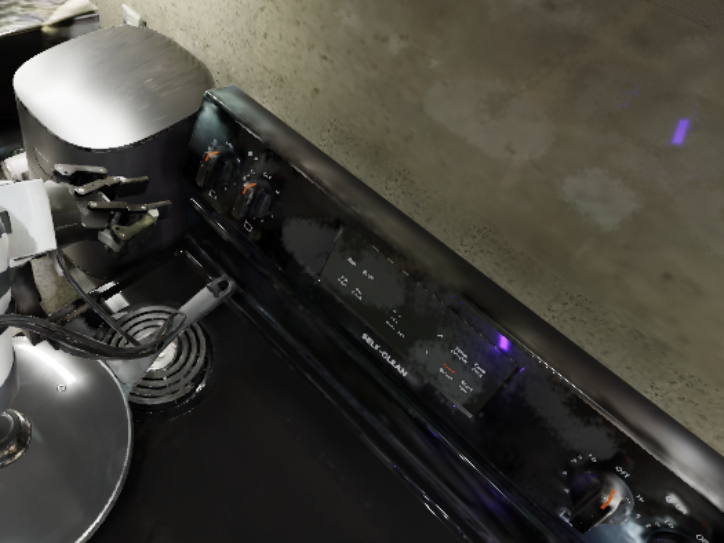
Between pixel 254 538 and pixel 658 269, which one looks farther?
pixel 254 538

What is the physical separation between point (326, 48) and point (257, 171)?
0.179 meters

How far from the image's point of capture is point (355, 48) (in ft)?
2.230

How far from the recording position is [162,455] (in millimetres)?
733

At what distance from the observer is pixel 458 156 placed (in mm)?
673

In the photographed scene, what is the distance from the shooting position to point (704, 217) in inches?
21.60

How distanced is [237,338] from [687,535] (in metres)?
0.543

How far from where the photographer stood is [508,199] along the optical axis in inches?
26.13

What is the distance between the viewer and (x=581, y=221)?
62.4 cm

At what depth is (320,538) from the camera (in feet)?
2.407

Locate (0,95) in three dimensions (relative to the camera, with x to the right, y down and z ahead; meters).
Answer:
(-0.603, -0.292, 0.864)

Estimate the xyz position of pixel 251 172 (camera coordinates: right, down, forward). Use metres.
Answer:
(-0.145, -0.130, 0.728)

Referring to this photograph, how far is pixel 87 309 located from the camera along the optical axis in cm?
81.5

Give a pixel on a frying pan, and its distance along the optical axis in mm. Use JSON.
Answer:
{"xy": [128, 374], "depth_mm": 707}

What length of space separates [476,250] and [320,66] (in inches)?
11.91

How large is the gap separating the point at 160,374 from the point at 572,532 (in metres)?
0.502
